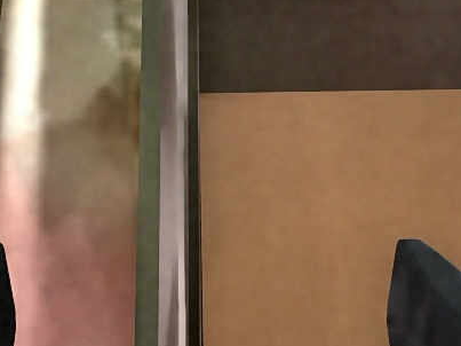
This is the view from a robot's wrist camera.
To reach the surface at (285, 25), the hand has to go right.
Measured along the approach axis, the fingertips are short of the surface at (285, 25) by 12.2 cm.
